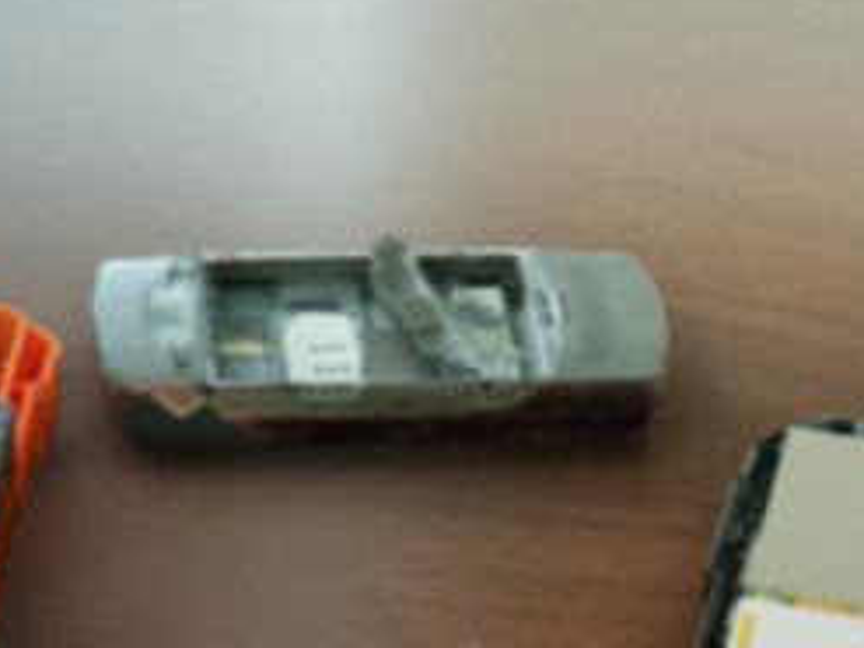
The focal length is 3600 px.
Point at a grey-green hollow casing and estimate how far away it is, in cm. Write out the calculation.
Pixel: (299, 316)
Edge pixels: (91, 353), (668, 344)
Size in pixels = √((668 - 91)² + (353 - 344)²) = 577 px
Real size ≈ 10.9 cm
Depth = focal length × real size / size in pixels = 3600 × 10.9 / 577 = 68.0 cm
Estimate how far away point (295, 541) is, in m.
0.654
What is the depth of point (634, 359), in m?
0.687
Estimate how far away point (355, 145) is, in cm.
77.5
